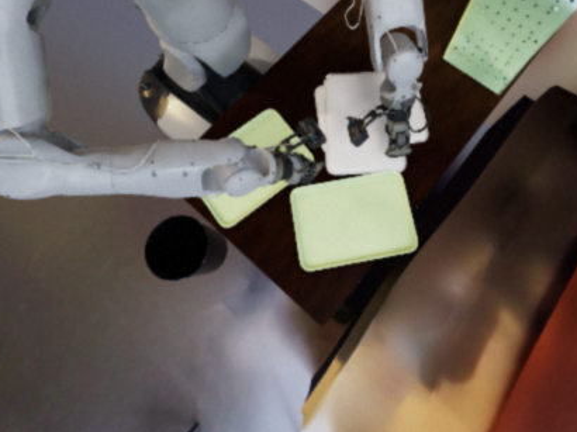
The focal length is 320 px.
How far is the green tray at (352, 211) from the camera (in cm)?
83.4
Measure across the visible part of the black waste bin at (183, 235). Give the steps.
True span ≈ 26.6 cm
Edges: (178, 215), (191, 277)
Span in the image = sqrt((191 - 178)^2 + (277 - 215)^2) = 63 px
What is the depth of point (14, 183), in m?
0.485
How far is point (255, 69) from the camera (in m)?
1.422
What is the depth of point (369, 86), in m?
0.921
